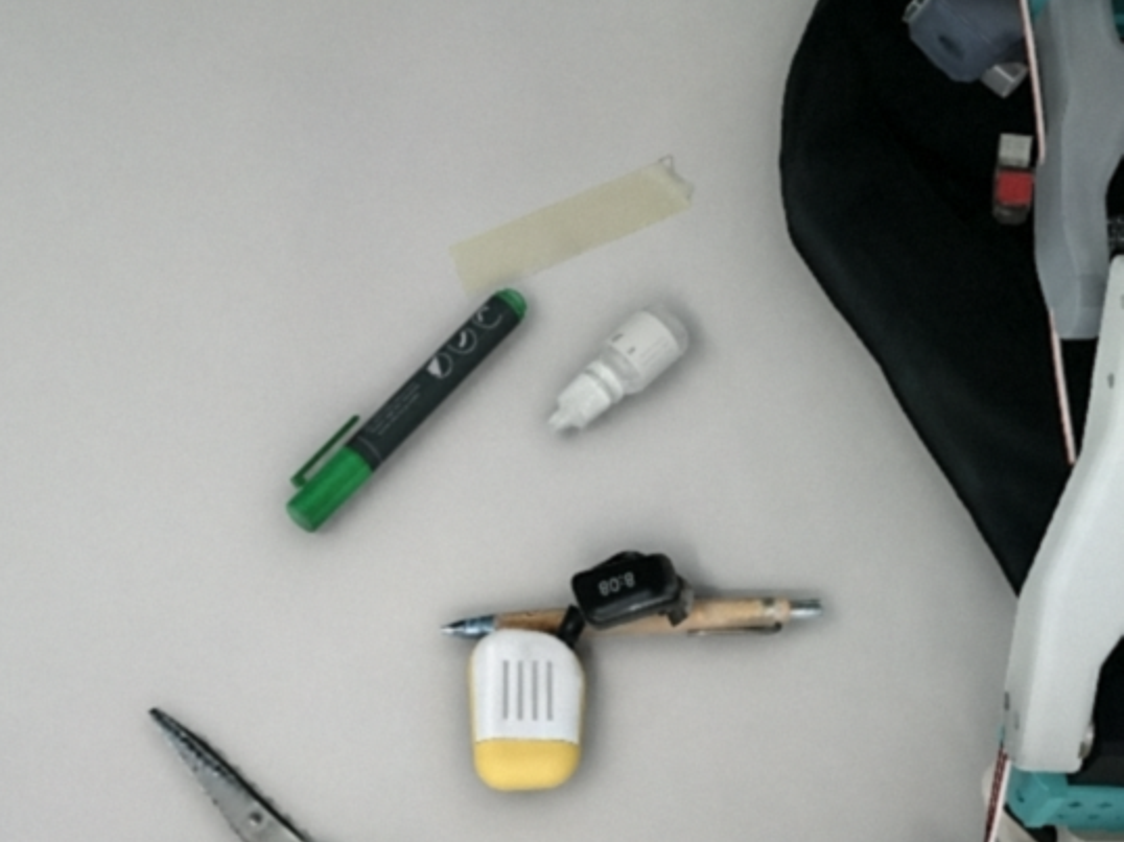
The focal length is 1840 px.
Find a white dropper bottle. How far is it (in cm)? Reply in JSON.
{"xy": [644, 345], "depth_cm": 69.2}
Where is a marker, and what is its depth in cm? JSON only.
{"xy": [496, 329], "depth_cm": 71.1}
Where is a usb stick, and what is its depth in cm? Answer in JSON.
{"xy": [1005, 205], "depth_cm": 71.0}
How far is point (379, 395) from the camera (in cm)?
71.8
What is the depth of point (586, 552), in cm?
67.9
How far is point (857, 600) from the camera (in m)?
0.663
